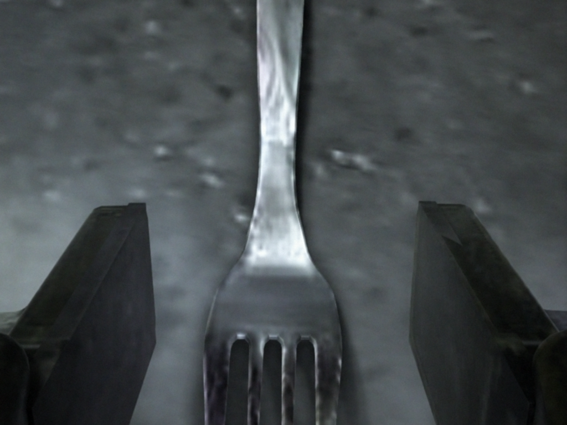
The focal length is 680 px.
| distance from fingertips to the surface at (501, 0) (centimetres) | 10.0 |
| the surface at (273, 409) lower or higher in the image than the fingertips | lower |
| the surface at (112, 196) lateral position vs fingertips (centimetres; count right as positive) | -3.5 |
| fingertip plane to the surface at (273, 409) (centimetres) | 1.4 |
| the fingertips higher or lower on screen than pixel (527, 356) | higher |
